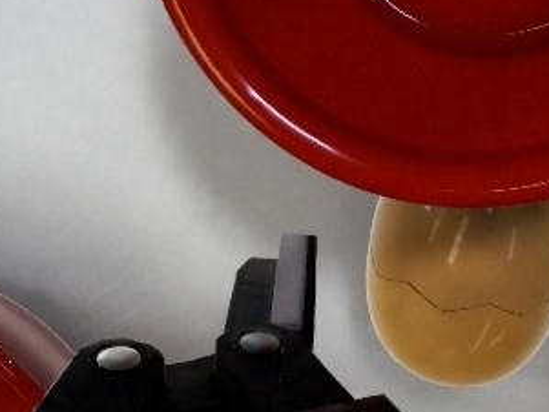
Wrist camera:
Q1. Give the depth of the spot at pixel (x=340, y=26) relative to the camera. Reply in plain English.
A1. Maybe 17.4 cm.

Q2. Camera-to-spot at pixel (x=475, y=221) range? Reply in plain English.
A2. 17.1 cm from the camera.

Q3. what depth is the spot at pixel (x=303, y=50) at
Reply in plain English.
A3. Around 15.2 cm.

Q4. From the camera's point of view, is the spot at pixel (x=429, y=216) or the spot at pixel (x=41, y=192) farther away? Reply in plain English.
A4. That would be the spot at pixel (x=41, y=192).

Q5. Is the gap between the camera and the spot at pixel (x=51, y=194) smaller than 16 cm? Return a boolean.
A5. False

Q6. Camera-to-spot at pixel (x=117, y=123) range? Reply in plain English.
A6. About 23.1 cm from the camera.

